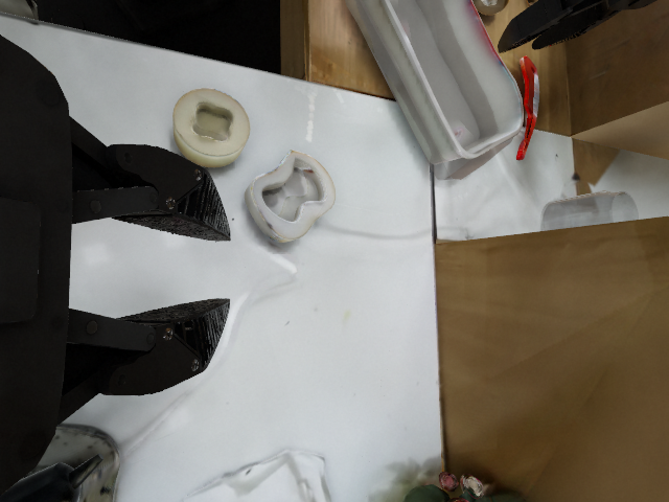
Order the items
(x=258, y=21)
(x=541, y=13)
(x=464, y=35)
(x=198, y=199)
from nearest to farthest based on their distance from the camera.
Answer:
(x=198, y=199) < (x=541, y=13) < (x=464, y=35) < (x=258, y=21)

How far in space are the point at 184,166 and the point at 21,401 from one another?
0.098m

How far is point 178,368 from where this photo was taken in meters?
0.131

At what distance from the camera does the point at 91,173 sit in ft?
0.341

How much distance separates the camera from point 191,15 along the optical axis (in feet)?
2.543

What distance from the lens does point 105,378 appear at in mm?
99

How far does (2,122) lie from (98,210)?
38 millimetres

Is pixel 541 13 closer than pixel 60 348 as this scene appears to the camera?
No

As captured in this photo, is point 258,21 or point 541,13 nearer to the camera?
point 541,13

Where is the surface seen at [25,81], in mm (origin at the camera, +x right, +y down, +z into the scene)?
(-57, -31, 63)

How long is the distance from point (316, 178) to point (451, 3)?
29.6cm

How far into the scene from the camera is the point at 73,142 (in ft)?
0.305

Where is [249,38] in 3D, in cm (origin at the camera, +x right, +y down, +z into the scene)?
(-21.2, -52.9, 84.7)

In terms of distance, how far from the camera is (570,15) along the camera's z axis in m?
0.370

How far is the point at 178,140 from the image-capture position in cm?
30.8

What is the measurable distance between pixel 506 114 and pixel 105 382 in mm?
500

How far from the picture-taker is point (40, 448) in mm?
64
